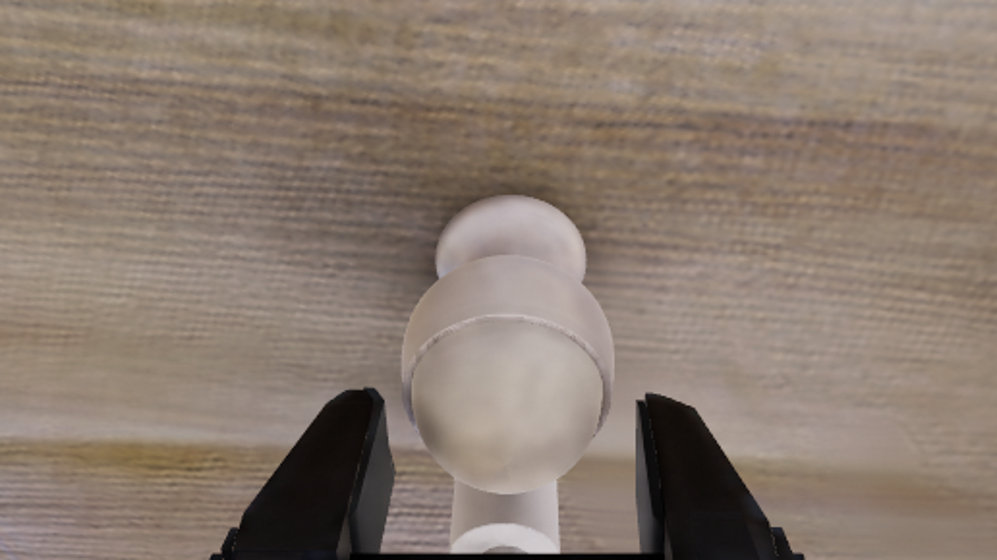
estimated width of the egg seen at 505,404 - 40 mm
measured depth of the egg cup seen at 538,255 - 216 mm
